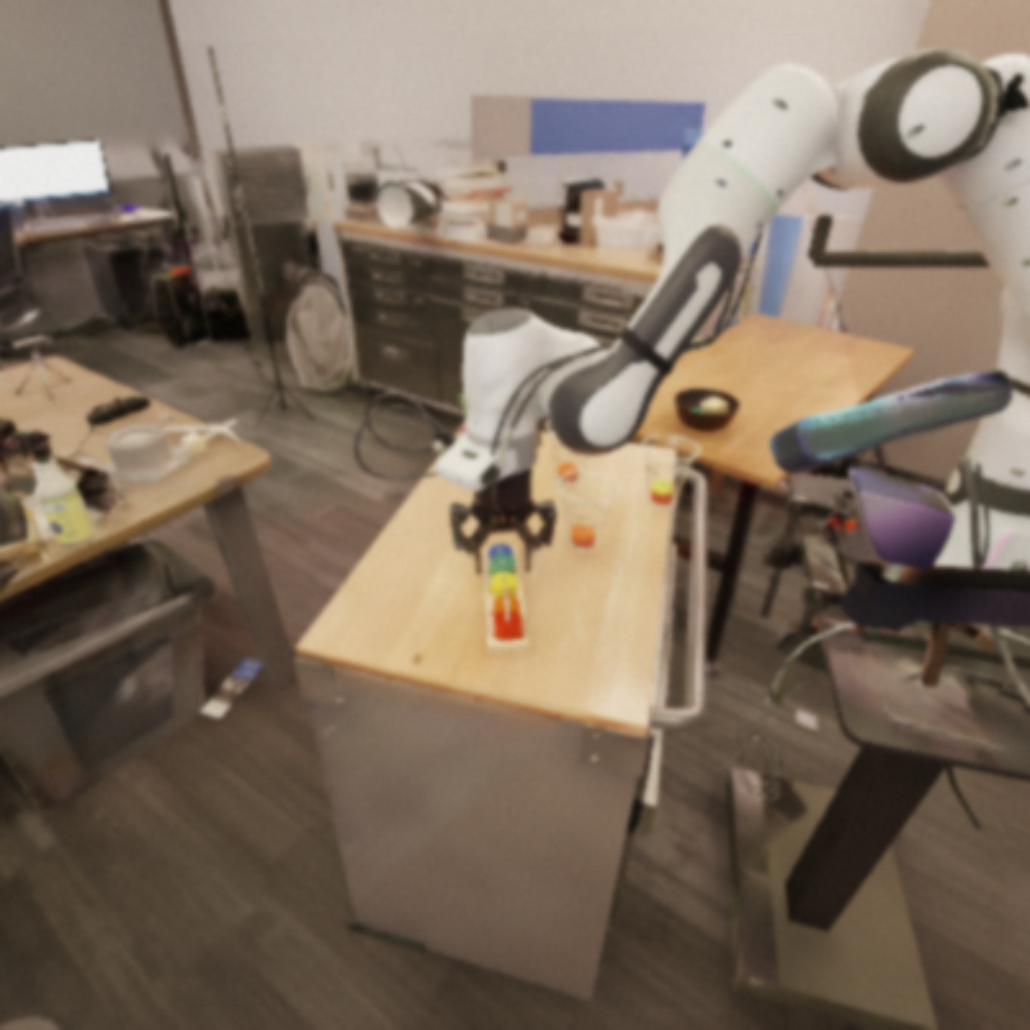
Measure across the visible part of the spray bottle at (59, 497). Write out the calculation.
Real size ≈ 23.9 cm
Edges: (30, 432), (80, 545)
Size in the image = √((80 − 30)² + (545 − 432)²) = 124 px
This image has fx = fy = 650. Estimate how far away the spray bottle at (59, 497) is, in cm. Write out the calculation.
Depth = focal length × real size ÷ size in the image = 650 × 23.9 ÷ 124 = 125.3 cm
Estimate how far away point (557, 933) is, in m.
1.054
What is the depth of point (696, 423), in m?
1.699
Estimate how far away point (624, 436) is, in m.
0.675
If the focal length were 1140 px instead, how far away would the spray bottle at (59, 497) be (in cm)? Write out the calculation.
Depth = focal length × real size ÷ size in the image = 1140 × 23.9 ÷ 124 = 219.7 cm
